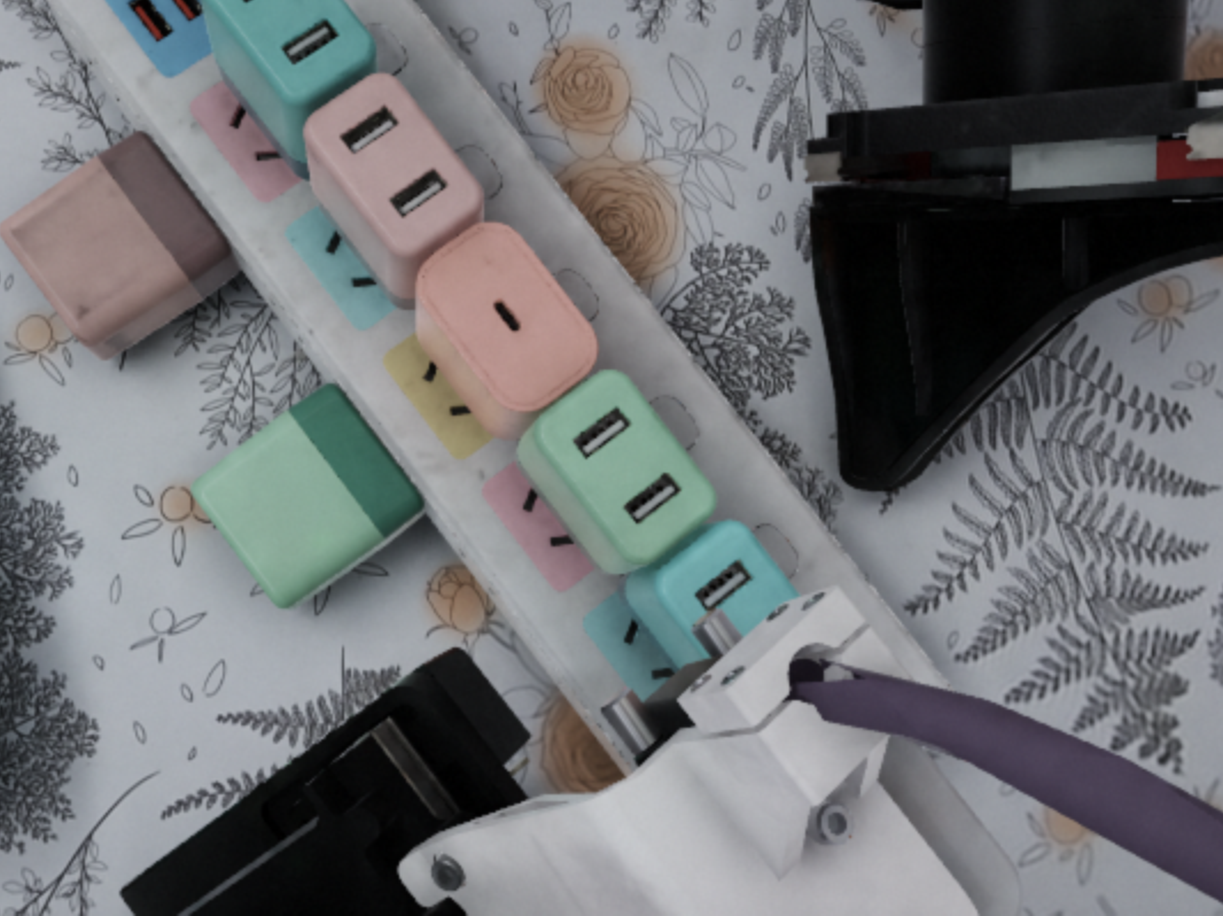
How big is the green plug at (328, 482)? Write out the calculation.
Physical size: about 4.5 cm
Edges: (235, 553), (381, 443)
Size in the image = sqrt((381 - 235)^2 + (553 - 443)^2) = 183 px
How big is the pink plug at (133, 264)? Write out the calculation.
Physical size: about 4.5 cm
Edges: (66, 174), (173, 319)
Size in the image = sqrt((173 - 66)^2 + (319 - 174)^2) = 180 px
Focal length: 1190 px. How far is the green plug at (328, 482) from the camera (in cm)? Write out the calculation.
Distance = focal length * physical size / size in the image = 1190 * 4.5 / 183 = 29.3 cm
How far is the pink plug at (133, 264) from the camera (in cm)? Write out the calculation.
Distance = focal length * physical size / size in the image = 1190 * 4.5 / 180 = 29.8 cm
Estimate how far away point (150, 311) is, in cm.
30.7
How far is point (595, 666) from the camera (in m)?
0.30
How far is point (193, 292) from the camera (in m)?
0.32
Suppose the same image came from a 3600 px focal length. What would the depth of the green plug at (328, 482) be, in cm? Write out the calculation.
Distance = focal length * physical size / size in the image = 3600 * 4.5 / 183 = 88.5 cm
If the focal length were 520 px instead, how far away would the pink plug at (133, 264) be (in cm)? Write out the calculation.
Distance = focal length * physical size / size in the image = 520 * 4.5 / 180 = 13.0 cm
